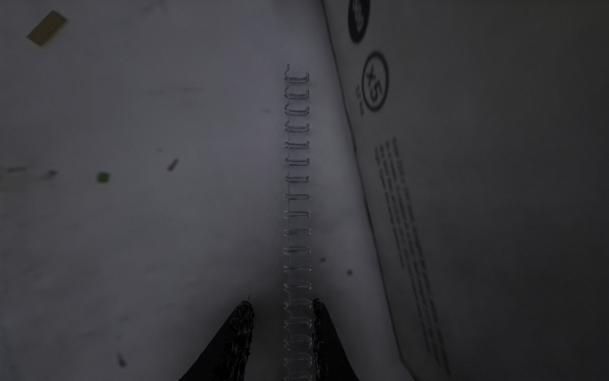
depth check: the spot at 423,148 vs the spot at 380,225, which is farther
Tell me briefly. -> It would be the spot at 380,225.
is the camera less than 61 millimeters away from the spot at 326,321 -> Nope
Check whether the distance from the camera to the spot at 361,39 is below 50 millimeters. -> Nope
